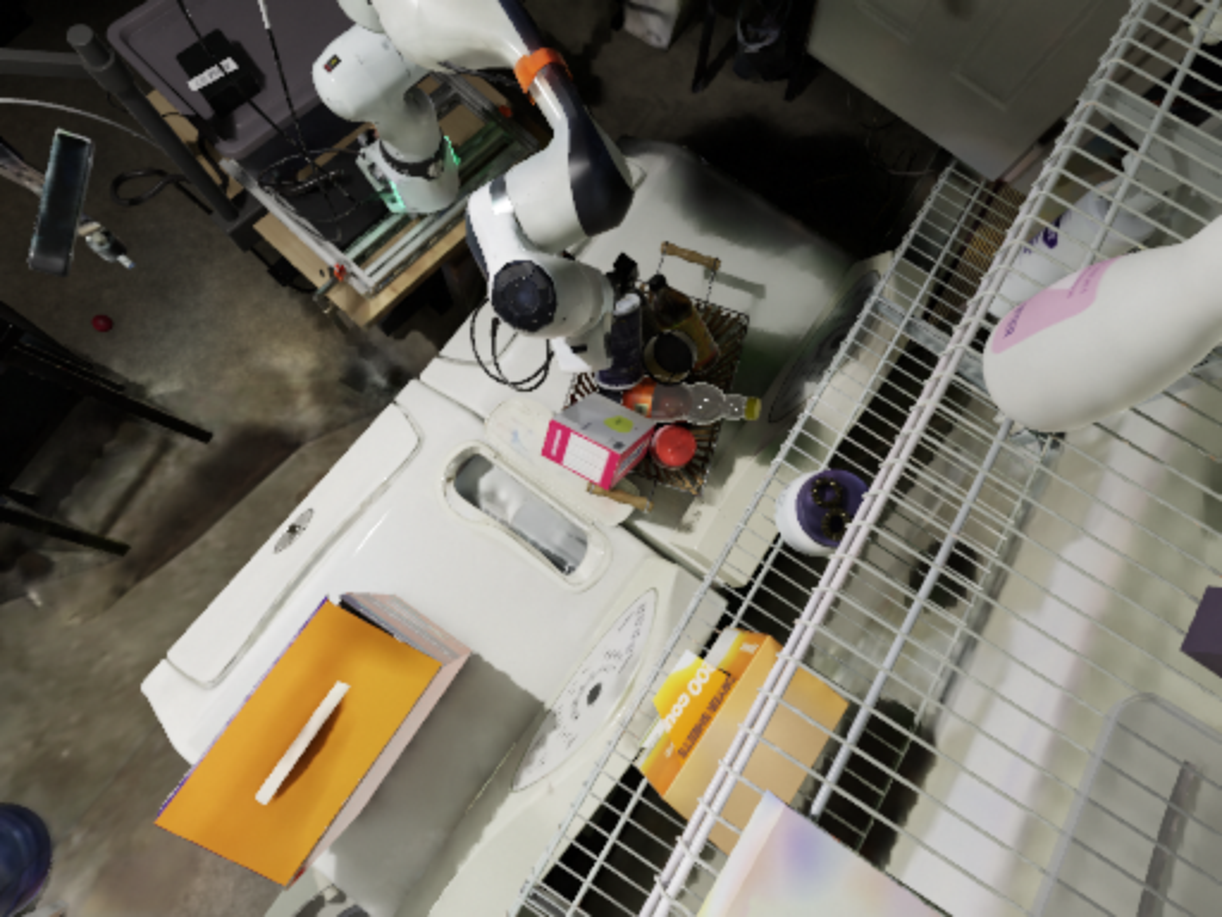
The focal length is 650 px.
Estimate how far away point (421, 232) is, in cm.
137.4
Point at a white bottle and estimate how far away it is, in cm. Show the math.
Position in the image: (1041, 354)
Endpoints: (1089, 265), (1143, 400)
Size in the image = √((1143 − 1089)² + (400 − 265)²) = 145 px
Actual size ≈ 8.6 cm
Distance = focal length × actual size ÷ size in the image = 650 × 8.6 ÷ 145 = 38.6 cm
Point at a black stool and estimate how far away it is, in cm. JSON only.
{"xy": [8, 345], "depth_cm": 134.7}
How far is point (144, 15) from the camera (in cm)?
128.8
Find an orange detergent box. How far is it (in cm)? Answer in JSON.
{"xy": [294, 770], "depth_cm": 72.3}
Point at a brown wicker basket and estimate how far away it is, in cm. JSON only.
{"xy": [712, 266], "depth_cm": 108.5}
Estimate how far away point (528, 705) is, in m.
1.024
